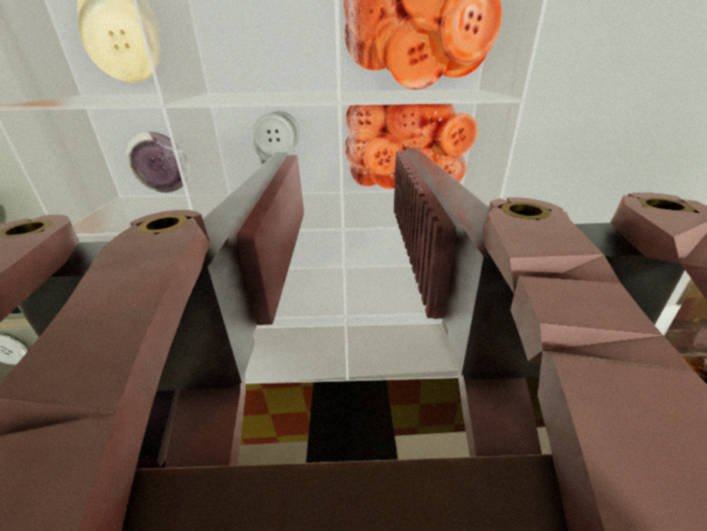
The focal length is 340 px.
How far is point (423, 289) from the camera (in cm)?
6.8
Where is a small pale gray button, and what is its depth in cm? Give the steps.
Position in the image: (267, 127)
Edge pixels: (254, 137), (292, 130)
Size in the image = √((292 - 254)² + (137 - 130)²) = 39 px
Physical size ≈ 1.7 cm
Depth = focal length × physical size / size in the image = 340 × 1.7 / 39 = 14.8 cm
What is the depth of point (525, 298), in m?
0.030
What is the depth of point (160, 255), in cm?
3.7
